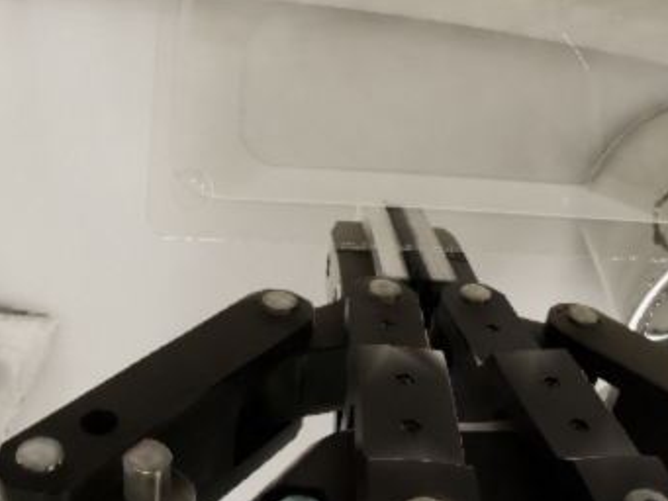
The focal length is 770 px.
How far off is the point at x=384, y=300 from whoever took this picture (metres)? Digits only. 0.124
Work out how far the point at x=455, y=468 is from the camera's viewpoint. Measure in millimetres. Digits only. 81
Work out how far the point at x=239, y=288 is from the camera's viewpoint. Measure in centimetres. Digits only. 31.6
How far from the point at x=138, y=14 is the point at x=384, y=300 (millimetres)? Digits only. 148
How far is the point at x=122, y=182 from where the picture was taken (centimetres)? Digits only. 27.3
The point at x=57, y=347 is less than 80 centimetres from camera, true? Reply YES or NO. YES
